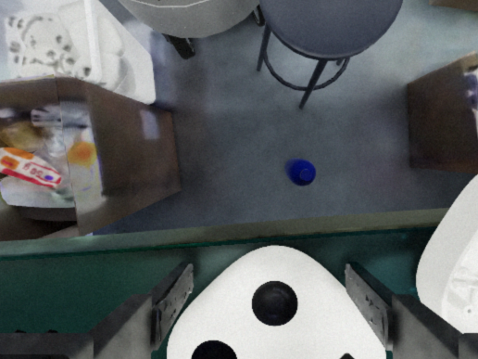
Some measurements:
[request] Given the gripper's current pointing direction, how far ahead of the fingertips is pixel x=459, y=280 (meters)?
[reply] approximately 0.005m
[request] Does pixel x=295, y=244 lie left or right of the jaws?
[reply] right
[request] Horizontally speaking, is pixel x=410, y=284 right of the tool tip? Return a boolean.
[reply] true
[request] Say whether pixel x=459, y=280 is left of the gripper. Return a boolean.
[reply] false
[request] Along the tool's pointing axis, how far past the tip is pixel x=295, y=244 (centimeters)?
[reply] approximately 0.7cm
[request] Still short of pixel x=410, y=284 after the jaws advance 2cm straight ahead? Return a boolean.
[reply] false
